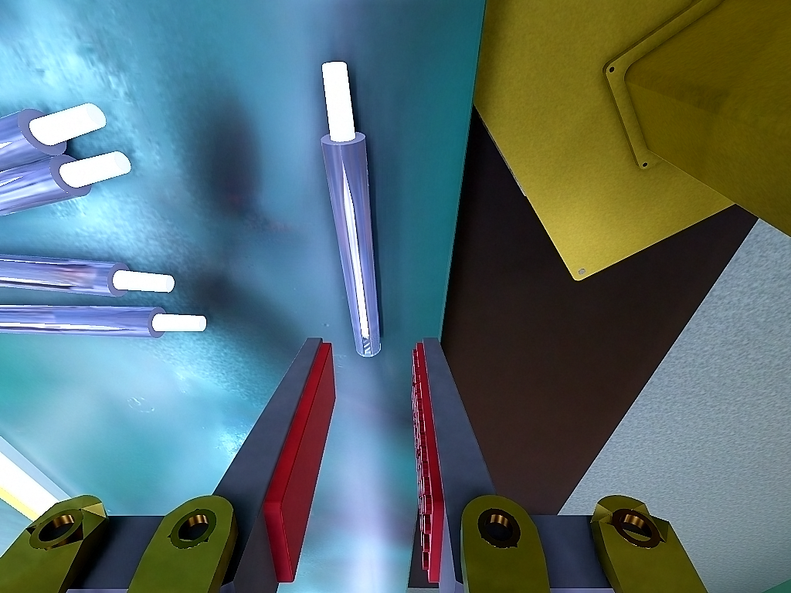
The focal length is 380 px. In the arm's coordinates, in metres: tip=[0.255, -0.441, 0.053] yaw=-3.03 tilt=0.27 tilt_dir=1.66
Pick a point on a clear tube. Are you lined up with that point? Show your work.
Clear tube: pixel (360, 279)
Going straight down, the gripper lands at: (381, 250)
Offset right in the picture ≈ -0.010 m
Offset up in the picture ≈ -0.007 m
Picture right, in the arm's axes = (cos(yaw), sin(yaw)) = (cos(-3.03), sin(-3.03)) = (-0.994, -0.111)
Picture up, in the arm's axes = (-sin(yaw), cos(yaw)) = (0.111, -0.994)
Move = offset right · picture right + offset up · picture up = -0.010 · (-0.994, -0.111) + (-0.007) · (0.111, -0.994) = (0.009, 0.008) m
New position = tip + move = (0.255, -0.441) + (0.009, 0.008) = (0.264, -0.433) m
Distance to move = √(0.009² + 0.008²) = 0.012 m
Lined up (within 0.02 m)? 0.012 < 0.02, so yes
